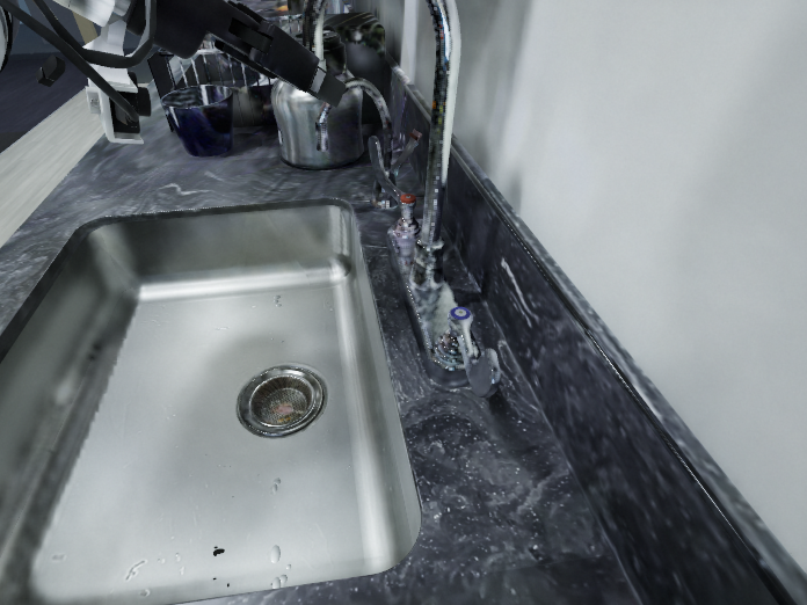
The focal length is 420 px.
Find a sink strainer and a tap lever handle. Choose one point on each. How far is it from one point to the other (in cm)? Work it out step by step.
Sink strainer: pixel (276, 407), depth: about 56.8 cm
Tap lever handle: pixel (488, 384), depth: about 25.5 cm
Gap in the image plane: about 20.3 cm
Depth gap = 56.8 - 25.5 = 31.3 cm
Total distance = sqrt(gap in the image plane^2 + depth gap^2) = sqrt(20.3^2 + 31.3^2) = 37.3 cm
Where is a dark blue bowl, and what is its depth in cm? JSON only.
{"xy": [208, 108], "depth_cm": 70.7}
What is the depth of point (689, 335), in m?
0.22
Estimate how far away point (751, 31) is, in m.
0.17
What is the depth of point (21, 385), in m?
0.46
